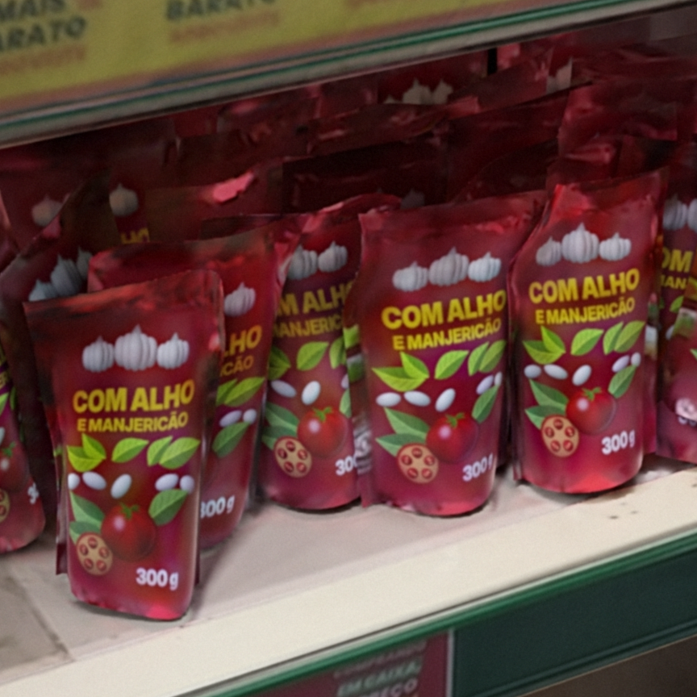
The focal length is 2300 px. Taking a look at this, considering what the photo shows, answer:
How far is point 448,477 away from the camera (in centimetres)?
127.0

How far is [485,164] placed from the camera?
1.331 meters

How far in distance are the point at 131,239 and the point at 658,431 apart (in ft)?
1.051

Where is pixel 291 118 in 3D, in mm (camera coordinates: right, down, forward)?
(-33, -133, 1327)

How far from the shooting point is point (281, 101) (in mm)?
1361

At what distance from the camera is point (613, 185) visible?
49.02 inches

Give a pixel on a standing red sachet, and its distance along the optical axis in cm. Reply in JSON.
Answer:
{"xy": [569, 258], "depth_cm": 125.8}

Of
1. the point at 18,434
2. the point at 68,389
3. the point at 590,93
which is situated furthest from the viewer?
the point at 590,93

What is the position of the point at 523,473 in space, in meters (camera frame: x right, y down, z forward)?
(0.100, 0.072, 1.308)

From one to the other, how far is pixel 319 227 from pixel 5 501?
0.734 feet

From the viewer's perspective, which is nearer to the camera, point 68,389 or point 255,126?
point 68,389

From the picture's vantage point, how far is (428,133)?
4.215 feet

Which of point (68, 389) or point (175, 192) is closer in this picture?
point (68, 389)

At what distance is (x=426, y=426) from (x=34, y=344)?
242mm

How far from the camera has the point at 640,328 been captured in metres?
1.276

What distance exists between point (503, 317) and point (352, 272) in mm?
87

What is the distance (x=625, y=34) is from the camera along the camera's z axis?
4.800 ft

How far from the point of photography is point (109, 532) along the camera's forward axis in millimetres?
1172
